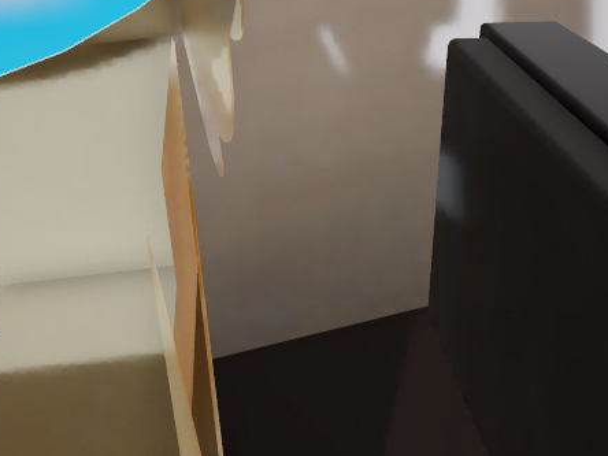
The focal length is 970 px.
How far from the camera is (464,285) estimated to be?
0.079m

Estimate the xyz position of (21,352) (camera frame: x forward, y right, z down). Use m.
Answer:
(0.211, -0.062, 0.027)

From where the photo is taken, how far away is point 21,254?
0.217m

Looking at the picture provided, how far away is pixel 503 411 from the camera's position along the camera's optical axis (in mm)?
70

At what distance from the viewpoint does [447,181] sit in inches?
3.28

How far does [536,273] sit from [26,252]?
0.173 metres

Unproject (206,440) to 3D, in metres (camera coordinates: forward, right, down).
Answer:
(0.198, -0.020, 0.043)

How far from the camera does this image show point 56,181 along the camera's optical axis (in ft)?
0.664

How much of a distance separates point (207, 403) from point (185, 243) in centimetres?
3.4

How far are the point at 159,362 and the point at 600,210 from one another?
6.59 inches

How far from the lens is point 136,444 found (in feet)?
0.646

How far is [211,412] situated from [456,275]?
12.9 cm

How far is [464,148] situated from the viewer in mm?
77

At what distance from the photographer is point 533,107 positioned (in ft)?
0.212

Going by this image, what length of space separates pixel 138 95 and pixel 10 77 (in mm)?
25

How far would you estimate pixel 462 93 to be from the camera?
0.078 metres

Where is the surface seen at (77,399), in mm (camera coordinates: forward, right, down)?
(204, -48, 36)
